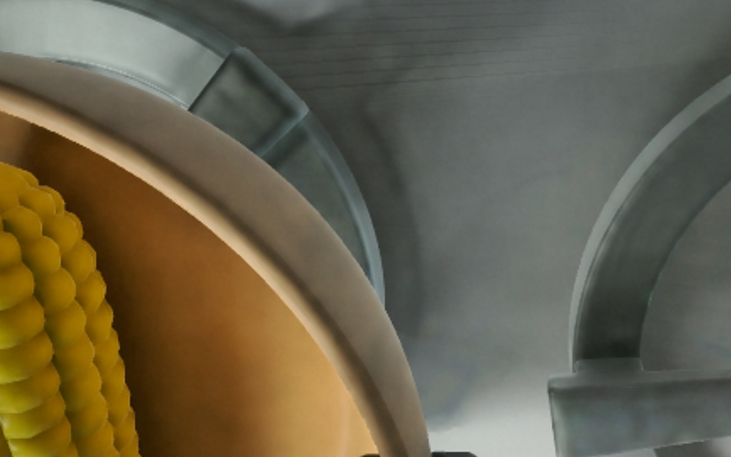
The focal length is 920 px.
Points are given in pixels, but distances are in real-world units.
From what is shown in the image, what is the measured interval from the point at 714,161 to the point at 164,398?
0.350 feet

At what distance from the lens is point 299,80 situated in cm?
18.7

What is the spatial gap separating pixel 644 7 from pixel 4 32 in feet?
0.401

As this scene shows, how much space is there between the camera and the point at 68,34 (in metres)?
0.181

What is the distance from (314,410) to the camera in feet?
0.474

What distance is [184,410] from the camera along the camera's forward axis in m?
0.148

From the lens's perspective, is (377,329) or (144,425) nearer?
(377,329)

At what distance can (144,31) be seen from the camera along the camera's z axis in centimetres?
17.8

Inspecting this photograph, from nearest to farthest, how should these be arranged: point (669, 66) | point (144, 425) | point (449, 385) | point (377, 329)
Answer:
point (377, 329) → point (144, 425) → point (669, 66) → point (449, 385)

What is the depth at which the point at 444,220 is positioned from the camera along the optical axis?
0.192 metres

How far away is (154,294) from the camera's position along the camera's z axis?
142 millimetres

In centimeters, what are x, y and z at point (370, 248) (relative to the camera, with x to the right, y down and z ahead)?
(0.1, 0.4, 18.8)

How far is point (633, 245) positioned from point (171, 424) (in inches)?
3.61

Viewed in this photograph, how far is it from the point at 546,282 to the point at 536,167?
0.082 feet

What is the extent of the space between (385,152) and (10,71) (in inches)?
4.07

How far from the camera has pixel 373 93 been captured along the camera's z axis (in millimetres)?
186

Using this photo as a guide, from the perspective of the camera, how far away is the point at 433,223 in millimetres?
192

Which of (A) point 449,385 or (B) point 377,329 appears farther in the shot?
(A) point 449,385

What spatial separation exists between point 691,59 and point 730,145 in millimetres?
19

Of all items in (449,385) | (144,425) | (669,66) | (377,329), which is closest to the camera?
(377,329)

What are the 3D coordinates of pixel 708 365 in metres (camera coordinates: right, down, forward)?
(0.073, 0.029, 0.193)

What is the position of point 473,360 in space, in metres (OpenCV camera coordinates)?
(0.024, 0.029, 0.200)

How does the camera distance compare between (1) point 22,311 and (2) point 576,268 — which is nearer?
(1) point 22,311
